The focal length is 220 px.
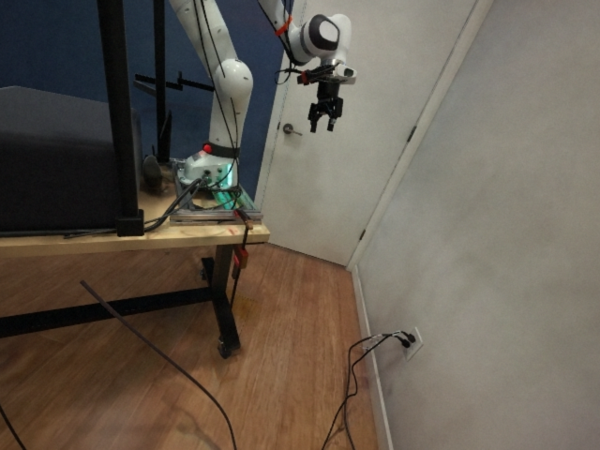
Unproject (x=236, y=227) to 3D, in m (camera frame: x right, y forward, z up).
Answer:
(-0.204, 0.678, -0.007)

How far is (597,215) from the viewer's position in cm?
53.5

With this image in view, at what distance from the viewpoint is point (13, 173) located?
0.36 meters

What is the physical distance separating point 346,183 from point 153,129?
147.0 cm

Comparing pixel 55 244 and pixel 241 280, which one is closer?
pixel 55 244

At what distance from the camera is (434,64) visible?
1.30m

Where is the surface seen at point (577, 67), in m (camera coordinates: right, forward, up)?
(0.723, 0.676, 0.416)

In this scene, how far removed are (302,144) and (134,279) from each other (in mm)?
1341

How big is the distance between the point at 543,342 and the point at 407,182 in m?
1.06

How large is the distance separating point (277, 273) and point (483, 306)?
117.3cm

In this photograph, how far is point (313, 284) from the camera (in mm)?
1658

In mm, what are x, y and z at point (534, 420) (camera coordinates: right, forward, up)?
(479, 521, -405)

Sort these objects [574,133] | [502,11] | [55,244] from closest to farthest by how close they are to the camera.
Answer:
[55,244] < [574,133] < [502,11]

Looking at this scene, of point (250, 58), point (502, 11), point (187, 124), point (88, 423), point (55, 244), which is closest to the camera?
point (55, 244)

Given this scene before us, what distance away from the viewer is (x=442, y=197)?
106.7 centimetres

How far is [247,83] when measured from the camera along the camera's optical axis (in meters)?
0.62

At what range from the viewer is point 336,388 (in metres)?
1.07

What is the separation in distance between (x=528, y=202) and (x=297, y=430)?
109.4 cm

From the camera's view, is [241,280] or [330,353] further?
[241,280]

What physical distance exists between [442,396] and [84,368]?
1.29 meters

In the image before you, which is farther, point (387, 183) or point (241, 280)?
point (387, 183)

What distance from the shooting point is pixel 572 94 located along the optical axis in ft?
2.19

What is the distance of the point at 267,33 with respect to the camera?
1.27 meters
